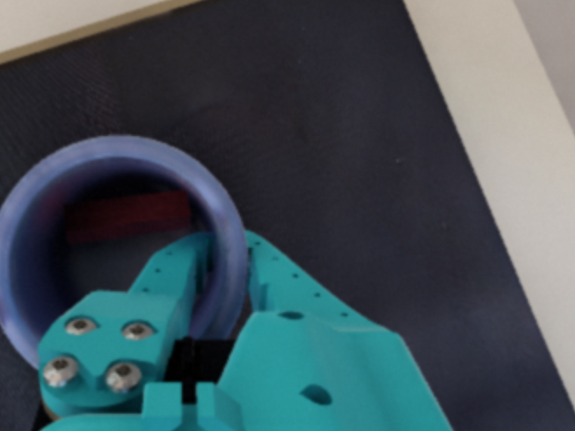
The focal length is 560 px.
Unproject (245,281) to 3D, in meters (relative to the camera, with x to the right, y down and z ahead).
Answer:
(-0.011, 0.017, 0.146)

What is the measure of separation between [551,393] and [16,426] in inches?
8.35

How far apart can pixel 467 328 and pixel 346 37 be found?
128 mm

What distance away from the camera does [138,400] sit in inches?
3.26

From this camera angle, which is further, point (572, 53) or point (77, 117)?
point (572, 53)

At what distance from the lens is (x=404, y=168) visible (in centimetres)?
24.2

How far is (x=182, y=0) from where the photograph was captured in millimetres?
229

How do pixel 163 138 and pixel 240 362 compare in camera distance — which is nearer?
pixel 240 362

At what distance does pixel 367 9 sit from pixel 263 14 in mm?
44

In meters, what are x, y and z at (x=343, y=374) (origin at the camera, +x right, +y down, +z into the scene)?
(0.008, 0.025, 0.094)

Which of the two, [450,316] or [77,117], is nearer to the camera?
[77,117]

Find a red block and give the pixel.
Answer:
(84, 222)

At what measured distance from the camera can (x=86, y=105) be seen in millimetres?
219

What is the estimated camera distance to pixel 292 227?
0.232 meters

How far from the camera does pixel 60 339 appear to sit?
0.087 metres

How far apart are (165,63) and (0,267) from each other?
0.403ft

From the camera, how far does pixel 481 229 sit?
0.246 m

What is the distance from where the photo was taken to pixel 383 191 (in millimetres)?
240
